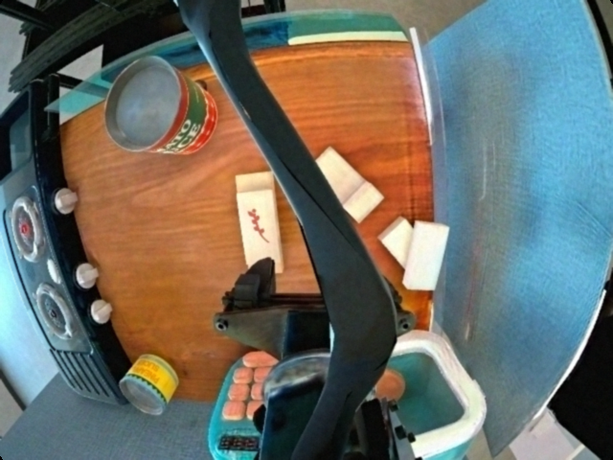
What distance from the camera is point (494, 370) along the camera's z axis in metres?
0.278

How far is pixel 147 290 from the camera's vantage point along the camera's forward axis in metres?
0.255

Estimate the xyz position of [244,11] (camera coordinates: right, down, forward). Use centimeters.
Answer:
(-19.5, -68.6, 61.0)

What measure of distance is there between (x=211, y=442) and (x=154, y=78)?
0.276 metres

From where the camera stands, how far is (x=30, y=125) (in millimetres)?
165

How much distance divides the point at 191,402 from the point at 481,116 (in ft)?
1.923

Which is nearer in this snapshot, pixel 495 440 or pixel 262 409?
pixel 262 409

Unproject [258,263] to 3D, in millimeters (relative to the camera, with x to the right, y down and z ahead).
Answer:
(-32, 22, 168)

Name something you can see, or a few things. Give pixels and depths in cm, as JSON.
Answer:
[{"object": "yellow pineapple can", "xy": [149, 395], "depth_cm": 23.7}, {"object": "rectangular block", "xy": [415, 278], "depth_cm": 21.7}, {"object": "dark toy stove", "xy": [37, 266], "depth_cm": 20.8}]

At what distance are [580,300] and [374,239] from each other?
0.856ft

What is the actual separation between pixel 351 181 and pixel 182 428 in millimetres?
362

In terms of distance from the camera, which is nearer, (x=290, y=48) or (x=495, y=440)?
(x=290, y=48)

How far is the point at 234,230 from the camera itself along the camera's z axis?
239 mm

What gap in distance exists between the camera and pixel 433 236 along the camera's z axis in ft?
0.686

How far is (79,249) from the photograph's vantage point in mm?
234

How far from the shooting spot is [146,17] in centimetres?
21.1

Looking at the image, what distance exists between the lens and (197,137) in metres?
0.194

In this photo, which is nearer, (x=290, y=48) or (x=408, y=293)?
(x=290, y=48)
